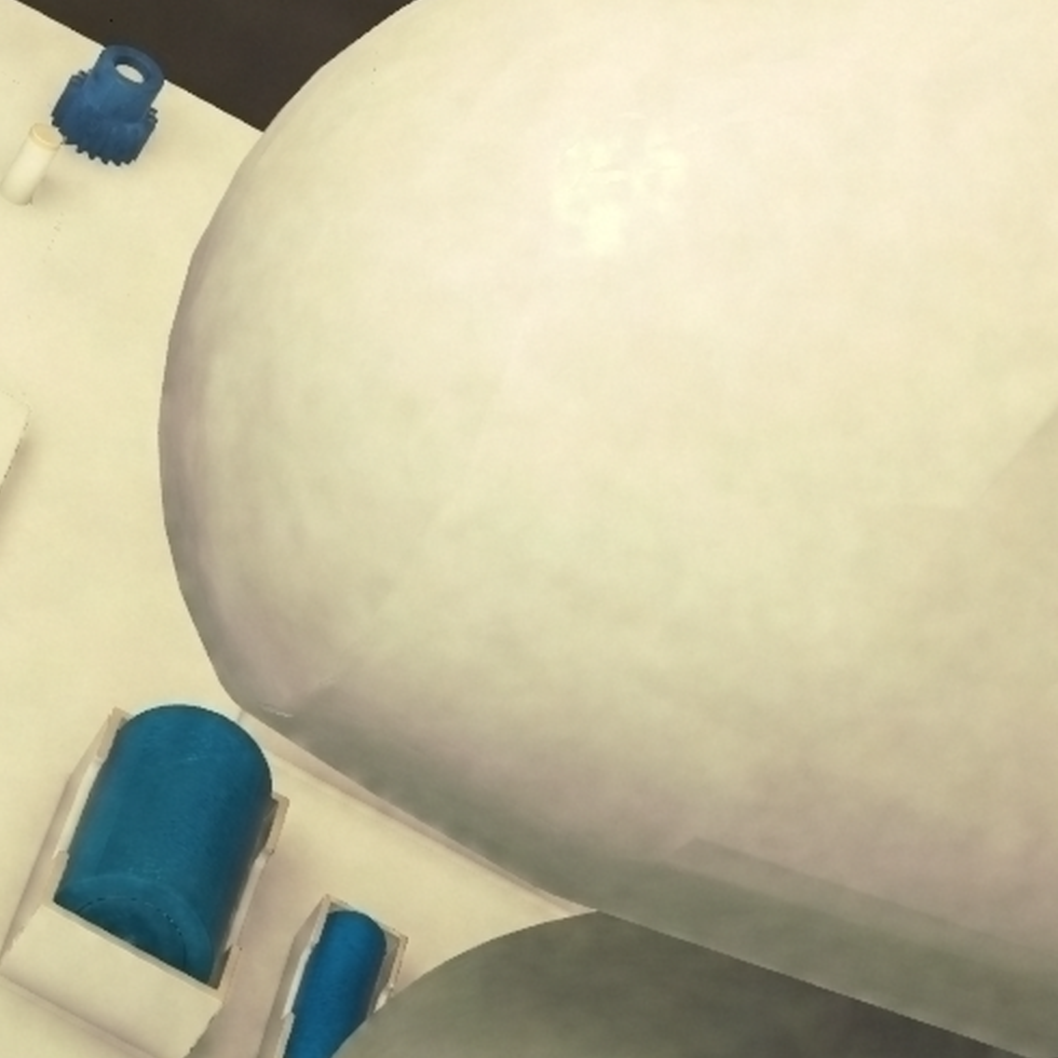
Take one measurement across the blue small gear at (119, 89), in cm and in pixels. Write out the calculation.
Real size ~ 2.5 cm
Edges: (86, 150), (140, 52)
Size in pixels = sqrt((140 - 86)**2 + (150 - 52)**2) = 112 px
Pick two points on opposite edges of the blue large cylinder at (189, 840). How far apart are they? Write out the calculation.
Real size ~ 3.2 cm
Edges: (86, 805), (249, 861)
Size in pixels = sqrt((249 - 86)**2 + (861 - 805)**2) = 172 px
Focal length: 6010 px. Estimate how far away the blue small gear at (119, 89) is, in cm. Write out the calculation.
Distance = focal length * real size / size in pixels = 6010 * 2.5 / 112 = 134.2 cm
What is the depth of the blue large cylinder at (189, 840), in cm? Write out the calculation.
Distance = focal length * real size / size in pixels = 6010 * 3.2 / 172 = 111.8 cm
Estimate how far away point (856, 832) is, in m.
0.676
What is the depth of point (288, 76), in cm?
142.5
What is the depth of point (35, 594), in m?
1.207
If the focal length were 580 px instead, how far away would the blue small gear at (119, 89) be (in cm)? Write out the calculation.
Distance = focal length * real size / size in pixels = 580 * 2.5 / 112 = 12.9 cm
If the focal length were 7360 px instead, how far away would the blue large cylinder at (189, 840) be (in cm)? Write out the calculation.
Distance = focal length * real size / size in pixels = 7360 * 3.2 / 172 = 136.9 cm
